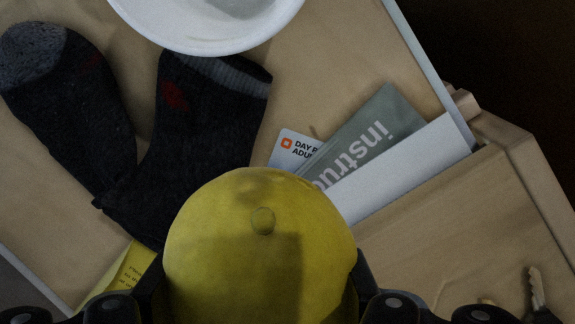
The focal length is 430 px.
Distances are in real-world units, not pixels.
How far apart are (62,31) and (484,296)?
33.2 cm

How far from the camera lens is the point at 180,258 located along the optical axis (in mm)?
120

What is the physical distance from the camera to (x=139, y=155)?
12.08 inches

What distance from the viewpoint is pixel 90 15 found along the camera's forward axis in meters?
0.275

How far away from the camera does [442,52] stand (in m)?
0.683

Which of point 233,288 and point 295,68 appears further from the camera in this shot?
point 295,68

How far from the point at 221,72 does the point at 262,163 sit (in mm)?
74

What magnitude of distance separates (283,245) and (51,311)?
0.493m

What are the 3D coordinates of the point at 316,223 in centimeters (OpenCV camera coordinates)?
(0.8, 1.7, 12.0)

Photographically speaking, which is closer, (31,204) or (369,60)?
(369,60)

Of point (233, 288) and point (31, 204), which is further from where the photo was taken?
point (31, 204)

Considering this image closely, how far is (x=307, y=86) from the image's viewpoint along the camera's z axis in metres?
0.290

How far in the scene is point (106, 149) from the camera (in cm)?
28.0

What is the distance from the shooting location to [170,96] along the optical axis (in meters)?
0.271

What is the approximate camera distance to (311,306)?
0.375 ft

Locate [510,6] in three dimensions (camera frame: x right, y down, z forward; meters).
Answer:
(0.197, -0.137, 0.376)

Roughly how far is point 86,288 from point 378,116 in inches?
10.49
